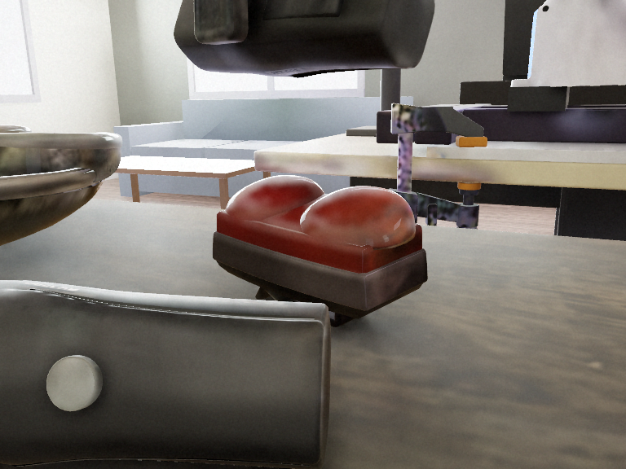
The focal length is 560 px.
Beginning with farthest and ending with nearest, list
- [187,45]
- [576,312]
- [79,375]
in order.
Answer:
[187,45], [576,312], [79,375]

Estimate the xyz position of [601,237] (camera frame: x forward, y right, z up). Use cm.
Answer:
(57.0, 29.6, -0.3)

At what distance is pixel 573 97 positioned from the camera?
112.6cm

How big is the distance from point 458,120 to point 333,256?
1.524 ft

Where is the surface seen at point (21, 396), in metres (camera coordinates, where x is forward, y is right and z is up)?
(0.090, -0.047, -0.026)

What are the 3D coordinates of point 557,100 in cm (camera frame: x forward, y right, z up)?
(59.4, 26.1, 14.4)

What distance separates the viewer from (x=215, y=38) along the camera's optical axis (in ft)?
0.611

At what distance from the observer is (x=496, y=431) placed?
111 millimetres

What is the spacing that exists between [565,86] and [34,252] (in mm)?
545

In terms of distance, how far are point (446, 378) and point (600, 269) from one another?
0.360 ft

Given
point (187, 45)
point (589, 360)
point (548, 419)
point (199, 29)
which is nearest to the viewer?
point (548, 419)

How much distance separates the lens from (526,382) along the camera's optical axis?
0.129 metres

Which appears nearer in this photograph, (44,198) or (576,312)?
(576,312)

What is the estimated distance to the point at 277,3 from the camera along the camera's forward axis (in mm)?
179

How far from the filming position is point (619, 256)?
22.4 cm

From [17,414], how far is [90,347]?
1.5 centimetres

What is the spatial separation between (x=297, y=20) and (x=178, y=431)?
0.426 ft

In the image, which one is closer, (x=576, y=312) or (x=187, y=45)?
(x=576, y=312)

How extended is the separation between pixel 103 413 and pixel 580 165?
53.4cm

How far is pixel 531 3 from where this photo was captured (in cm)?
123.5

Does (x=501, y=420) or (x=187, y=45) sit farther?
(x=187, y=45)

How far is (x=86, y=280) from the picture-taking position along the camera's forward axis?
0.206 m

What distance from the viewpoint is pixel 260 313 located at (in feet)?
0.316
